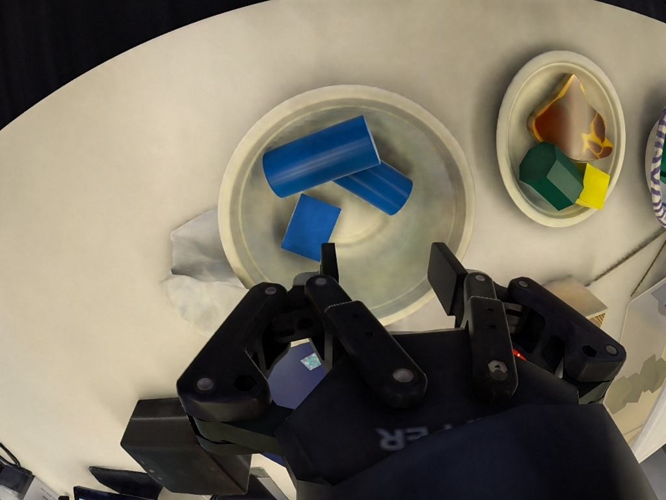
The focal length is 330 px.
What depth would a depth sensor at the camera report for the dark green block at 547,163?
A. 13cm
B. 20cm
C. 9cm

B

What depth would a depth sensor at the camera report for point 246,85?
A. 100cm
B. 46cm
C. 21cm

C

What depth would a depth sensor at the camera report for the long blue block at 332,148?
A. 17cm
B. 11cm

A

What depth would a depth sensor at the camera report for the small blue block at 309,224?
A. 69cm
B. 23cm
C. 120cm
D. 40cm

B

What depth would a depth sensor at the camera report for point 565,392?
A. 10cm
B. 15cm
C. 7cm
D. 5cm

C

What depth would a depth sensor at the camera report for point 543,251?
A. 3cm
B. 27cm
C. 6cm
D. 13cm

B

In this image, which is closer: point 594,101 or point 111,10?
A. point 594,101
B. point 111,10

A

